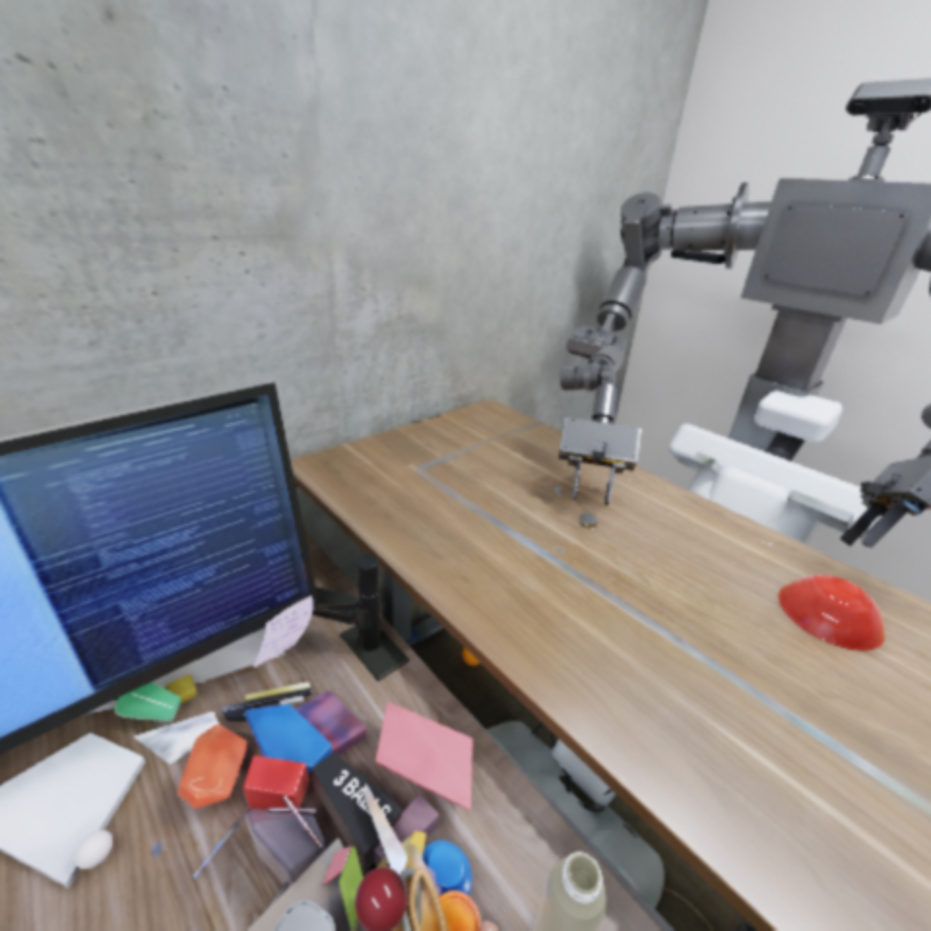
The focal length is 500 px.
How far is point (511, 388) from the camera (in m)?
1.730
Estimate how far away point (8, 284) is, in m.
0.822
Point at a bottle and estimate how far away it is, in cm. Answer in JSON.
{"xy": [565, 900], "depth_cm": 49.4}
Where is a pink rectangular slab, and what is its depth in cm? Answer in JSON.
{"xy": [404, 743], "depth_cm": 72.8}
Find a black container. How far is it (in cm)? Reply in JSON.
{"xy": [340, 805], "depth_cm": 65.7}
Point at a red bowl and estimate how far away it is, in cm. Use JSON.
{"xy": [848, 621], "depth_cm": 82.3}
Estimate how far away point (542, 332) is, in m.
1.715
